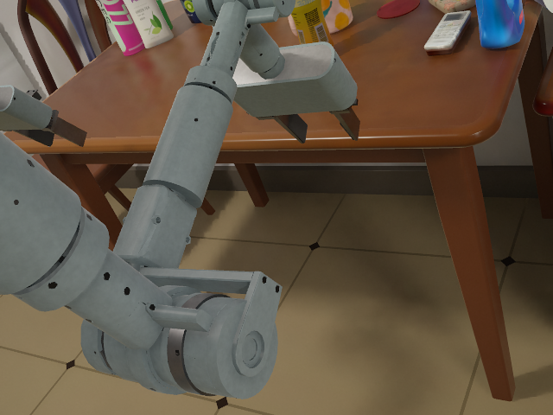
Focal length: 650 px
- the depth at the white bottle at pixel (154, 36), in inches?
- 67.3 inches
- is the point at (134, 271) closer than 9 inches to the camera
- no
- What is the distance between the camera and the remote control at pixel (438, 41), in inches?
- 44.7 inches
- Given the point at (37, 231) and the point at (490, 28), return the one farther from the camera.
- the point at (490, 28)
